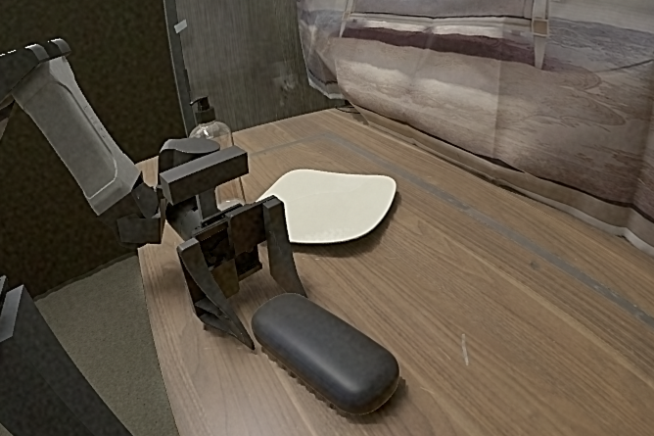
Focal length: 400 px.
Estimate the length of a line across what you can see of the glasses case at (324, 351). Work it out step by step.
Real span ≈ 6.7 cm
Opposite edges: (302, 381), (346, 322)
Apparent span = √((346 - 302)² + (381 - 322)²) = 74 px
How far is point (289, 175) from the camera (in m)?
0.67
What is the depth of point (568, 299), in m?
0.43
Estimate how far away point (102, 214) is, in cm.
37.6
